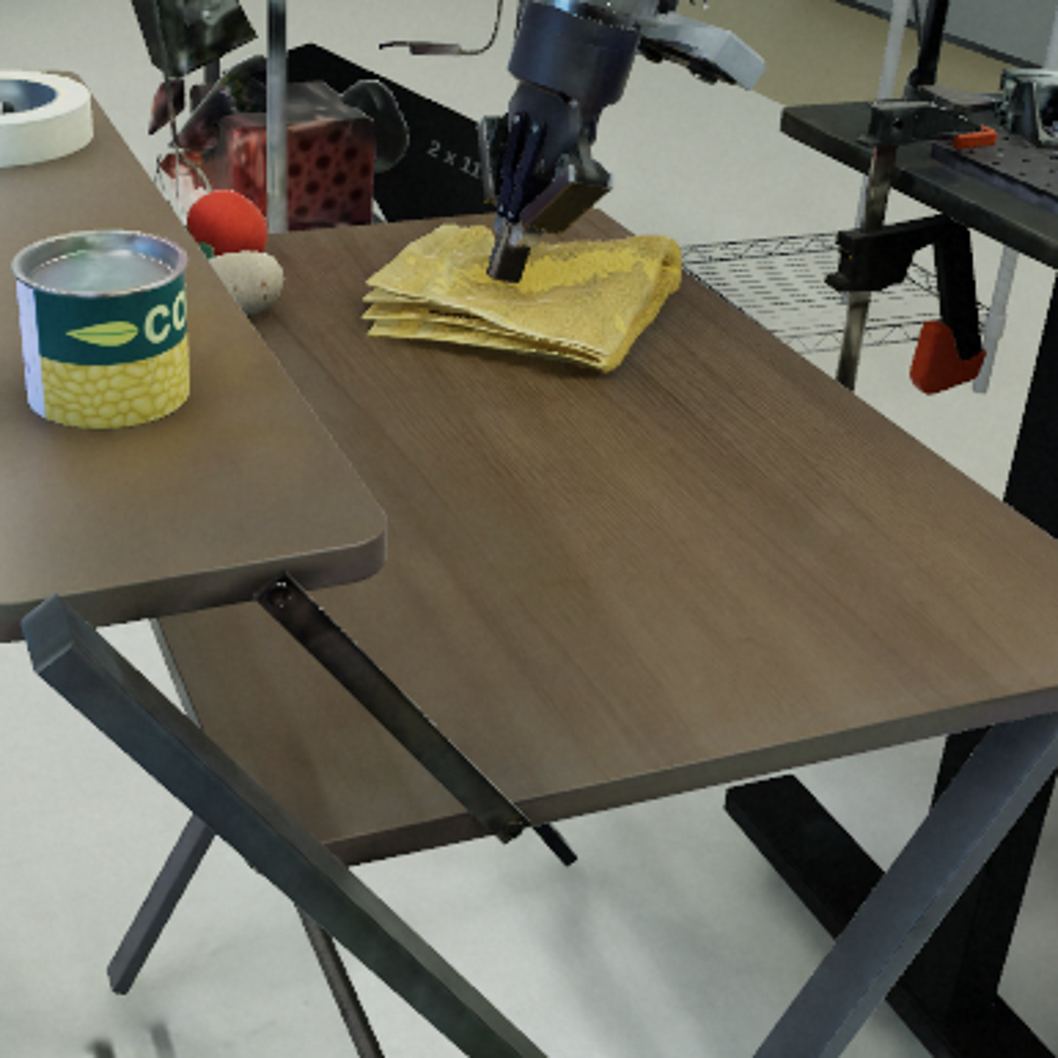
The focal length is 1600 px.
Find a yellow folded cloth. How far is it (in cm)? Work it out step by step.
Location: (570, 311)
Opposite edges: (374, 290), (664, 303)
Apparent size = sqrt((664 - 374)**2 + (303 - 290)**2) = 290 px
Real size ~ 19.2 cm
Depth = focal length * real size / apparent size = 1600 * 19.2 / 290 = 105.9 cm
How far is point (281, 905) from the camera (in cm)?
155.4
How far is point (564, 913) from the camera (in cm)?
155.4
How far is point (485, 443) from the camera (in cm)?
88.4
